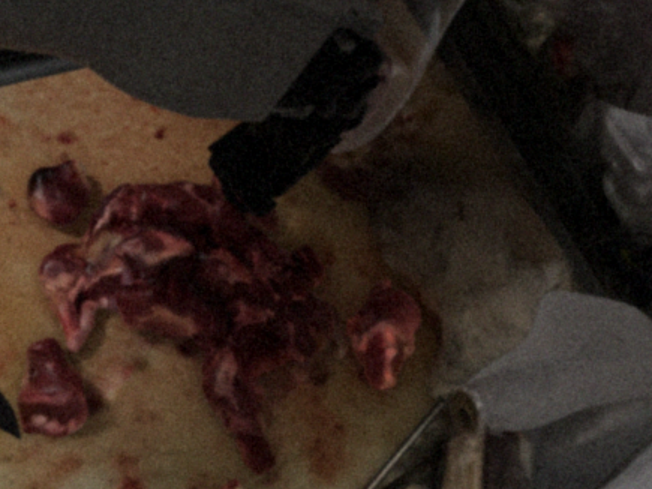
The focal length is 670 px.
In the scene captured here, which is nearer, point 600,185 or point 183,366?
point 183,366

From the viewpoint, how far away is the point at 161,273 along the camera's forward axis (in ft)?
1.93

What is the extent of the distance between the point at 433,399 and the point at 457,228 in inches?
7.11

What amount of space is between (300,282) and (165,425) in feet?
0.57

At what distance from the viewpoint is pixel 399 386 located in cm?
66.1

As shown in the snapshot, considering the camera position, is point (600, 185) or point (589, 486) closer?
point (589, 486)

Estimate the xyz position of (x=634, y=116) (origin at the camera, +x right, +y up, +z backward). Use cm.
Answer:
(42.7, 17.7, -92.1)

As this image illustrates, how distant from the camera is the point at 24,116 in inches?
24.66

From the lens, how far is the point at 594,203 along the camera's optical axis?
99.1 cm

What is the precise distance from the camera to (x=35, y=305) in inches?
22.38

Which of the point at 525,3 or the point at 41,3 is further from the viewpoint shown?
the point at 525,3

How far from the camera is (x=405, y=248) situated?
2.279 ft

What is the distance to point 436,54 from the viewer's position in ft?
2.79

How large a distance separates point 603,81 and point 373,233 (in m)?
0.49

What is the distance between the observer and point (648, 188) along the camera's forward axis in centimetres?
90.9

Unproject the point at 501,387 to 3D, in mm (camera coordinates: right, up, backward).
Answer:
(168, -137, -634)

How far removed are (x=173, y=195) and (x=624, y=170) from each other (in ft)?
2.09

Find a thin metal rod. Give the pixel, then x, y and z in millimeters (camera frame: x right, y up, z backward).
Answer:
(439, 408), at (112, -162, -654)
